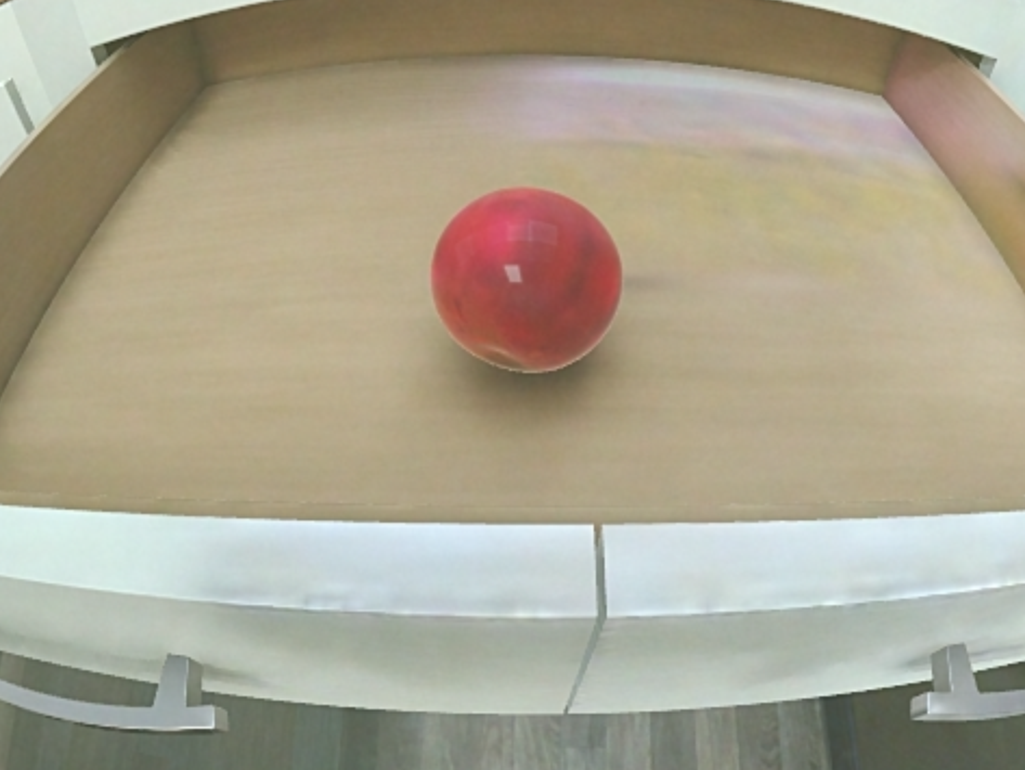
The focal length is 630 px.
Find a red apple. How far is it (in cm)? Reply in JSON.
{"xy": [553, 287], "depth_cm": 21.5}
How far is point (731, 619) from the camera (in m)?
0.12
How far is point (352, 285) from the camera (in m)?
0.31
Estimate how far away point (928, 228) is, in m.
0.35
